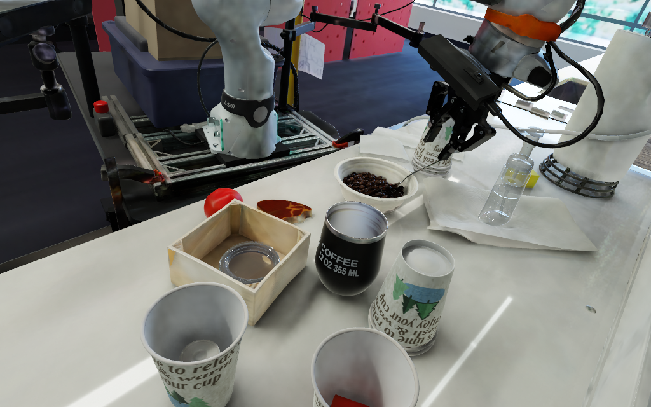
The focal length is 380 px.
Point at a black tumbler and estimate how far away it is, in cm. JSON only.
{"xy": [355, 221], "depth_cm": 53.2}
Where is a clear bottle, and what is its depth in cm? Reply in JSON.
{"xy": [492, 216], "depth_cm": 70.0}
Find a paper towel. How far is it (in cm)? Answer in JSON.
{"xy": [553, 223], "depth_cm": 73.1}
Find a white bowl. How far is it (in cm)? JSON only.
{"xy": [369, 164], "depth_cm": 75.9}
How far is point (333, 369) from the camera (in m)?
0.362
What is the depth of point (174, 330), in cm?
37.2
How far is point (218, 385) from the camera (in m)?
0.339
